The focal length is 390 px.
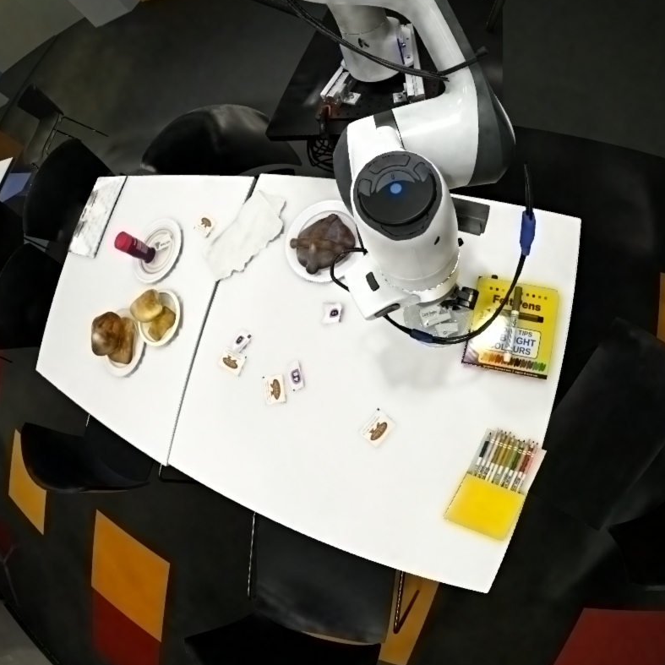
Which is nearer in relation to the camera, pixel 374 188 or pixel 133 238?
pixel 374 188

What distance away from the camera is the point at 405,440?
2.261 ft

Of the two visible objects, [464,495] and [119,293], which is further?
[119,293]

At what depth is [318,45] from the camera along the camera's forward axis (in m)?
0.942

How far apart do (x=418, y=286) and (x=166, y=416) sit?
0.740m

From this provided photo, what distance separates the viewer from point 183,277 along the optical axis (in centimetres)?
93.1

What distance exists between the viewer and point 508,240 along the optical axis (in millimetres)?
688

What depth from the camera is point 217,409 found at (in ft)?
2.719

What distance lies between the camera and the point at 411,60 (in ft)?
2.434

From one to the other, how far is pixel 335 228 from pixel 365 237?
0.501m

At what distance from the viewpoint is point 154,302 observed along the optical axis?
34.06 inches

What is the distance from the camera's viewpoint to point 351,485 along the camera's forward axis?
706 millimetres

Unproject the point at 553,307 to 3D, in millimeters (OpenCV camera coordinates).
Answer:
(398, -38, 623)

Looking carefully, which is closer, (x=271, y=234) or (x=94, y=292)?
(x=271, y=234)

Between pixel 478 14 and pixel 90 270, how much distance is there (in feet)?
4.693

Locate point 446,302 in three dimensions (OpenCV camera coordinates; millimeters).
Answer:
(163, -41, 538)

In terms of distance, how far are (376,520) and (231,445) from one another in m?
0.343
